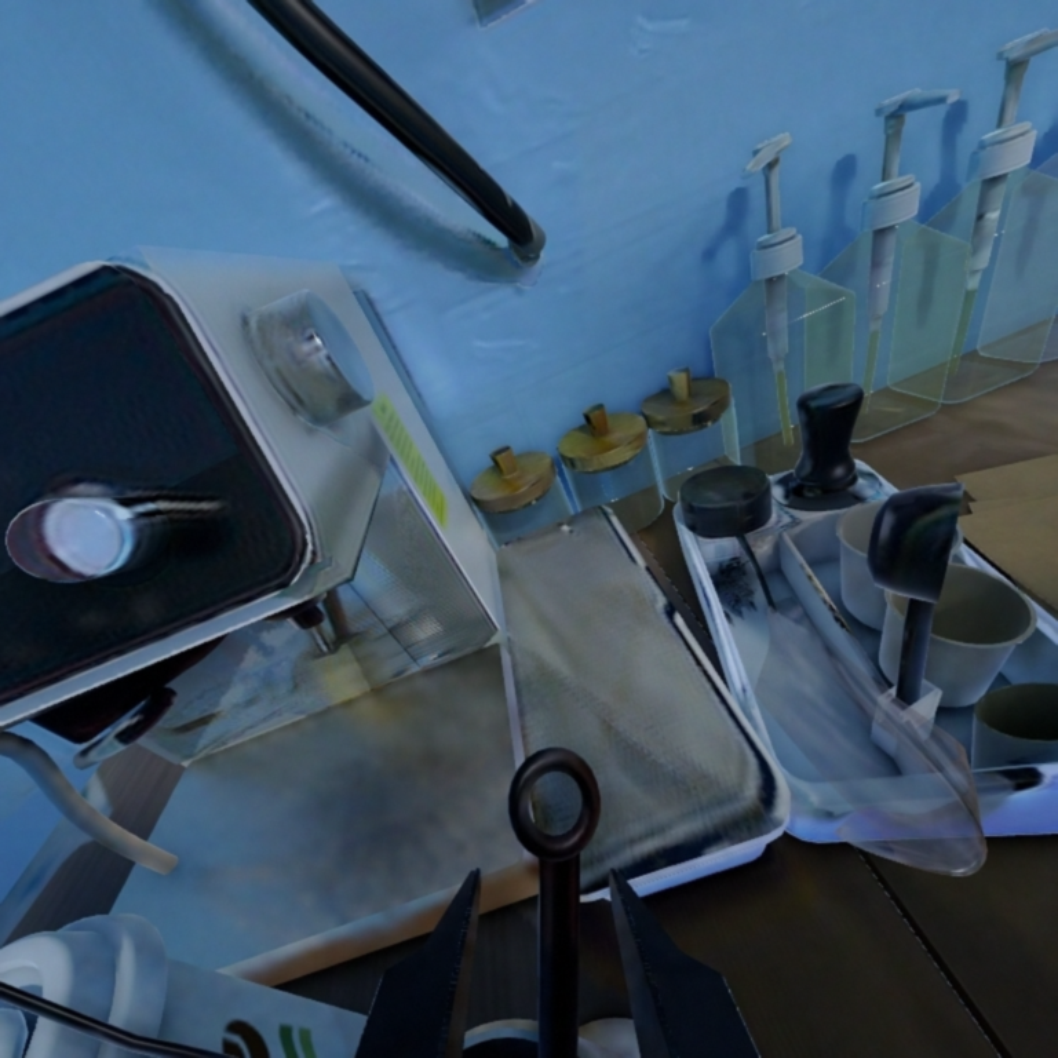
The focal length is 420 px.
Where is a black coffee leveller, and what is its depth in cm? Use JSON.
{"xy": [719, 514], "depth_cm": 31.0}
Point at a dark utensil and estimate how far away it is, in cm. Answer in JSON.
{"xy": [564, 850], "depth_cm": 9.0}
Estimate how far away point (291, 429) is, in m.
0.14
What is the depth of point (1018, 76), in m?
0.32
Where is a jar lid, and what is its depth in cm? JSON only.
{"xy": [503, 484], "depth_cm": 41.5}
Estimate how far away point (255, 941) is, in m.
0.22
